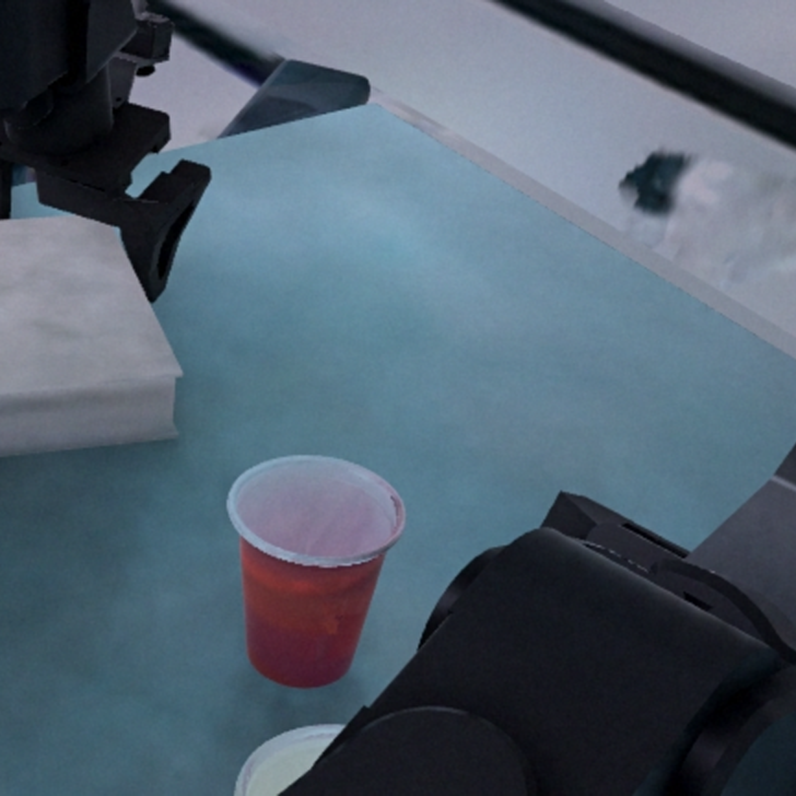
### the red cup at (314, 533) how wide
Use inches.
2.4 in

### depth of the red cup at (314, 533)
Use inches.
33.3 in

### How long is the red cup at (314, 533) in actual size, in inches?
3.8 in

